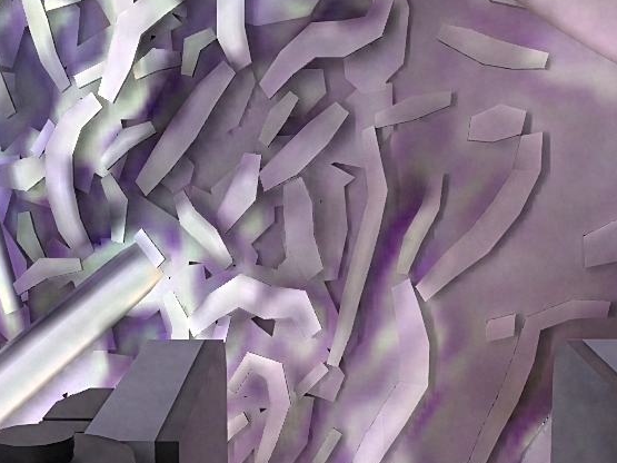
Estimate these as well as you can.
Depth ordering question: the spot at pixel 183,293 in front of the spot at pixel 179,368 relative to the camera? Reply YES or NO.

NO.

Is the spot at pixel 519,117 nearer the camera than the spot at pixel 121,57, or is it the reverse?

spot at pixel 519,117

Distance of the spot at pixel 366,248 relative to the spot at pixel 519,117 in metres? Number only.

0.038

